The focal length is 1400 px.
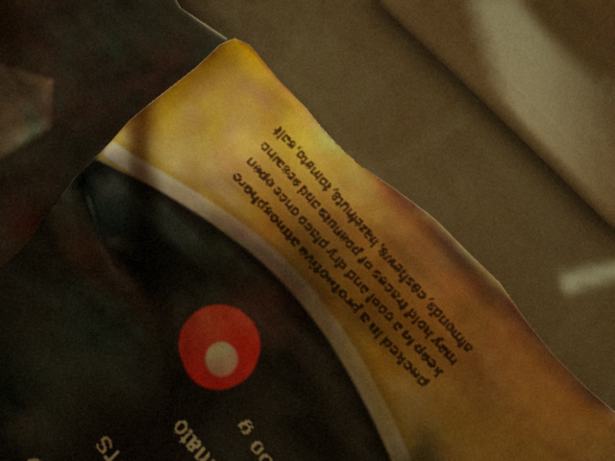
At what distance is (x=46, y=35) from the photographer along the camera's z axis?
38.6 cm

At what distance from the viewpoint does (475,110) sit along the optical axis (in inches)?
16.37

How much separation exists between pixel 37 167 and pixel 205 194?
0.318 ft

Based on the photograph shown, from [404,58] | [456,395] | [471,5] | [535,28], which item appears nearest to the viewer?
[456,395]

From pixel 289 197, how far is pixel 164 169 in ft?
0.09

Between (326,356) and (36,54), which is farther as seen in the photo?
(36,54)

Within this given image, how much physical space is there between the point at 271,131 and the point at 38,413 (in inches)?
3.06

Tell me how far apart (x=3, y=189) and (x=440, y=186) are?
0.415ft

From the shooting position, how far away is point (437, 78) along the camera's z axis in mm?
420

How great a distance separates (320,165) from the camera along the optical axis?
0.29 meters

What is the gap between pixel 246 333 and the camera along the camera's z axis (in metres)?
0.28

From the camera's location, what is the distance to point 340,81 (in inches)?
16.60

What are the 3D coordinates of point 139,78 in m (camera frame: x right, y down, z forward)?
(-0.047, -0.042, 0.389)

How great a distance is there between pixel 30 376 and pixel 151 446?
0.03 metres

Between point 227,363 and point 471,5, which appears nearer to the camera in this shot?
point 227,363

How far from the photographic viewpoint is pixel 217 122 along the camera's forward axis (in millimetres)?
295

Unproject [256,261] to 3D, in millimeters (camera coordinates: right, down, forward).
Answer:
(-11, 6, 288)

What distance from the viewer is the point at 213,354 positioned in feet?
0.94

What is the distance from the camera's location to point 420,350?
0.28 m

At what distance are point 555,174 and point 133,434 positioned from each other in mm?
172

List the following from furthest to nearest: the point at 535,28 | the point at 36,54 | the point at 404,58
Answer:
the point at 404,58, the point at 36,54, the point at 535,28

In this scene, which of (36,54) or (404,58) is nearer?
(36,54)

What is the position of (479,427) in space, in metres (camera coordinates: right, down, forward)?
(0.034, 0.040, 0.279)
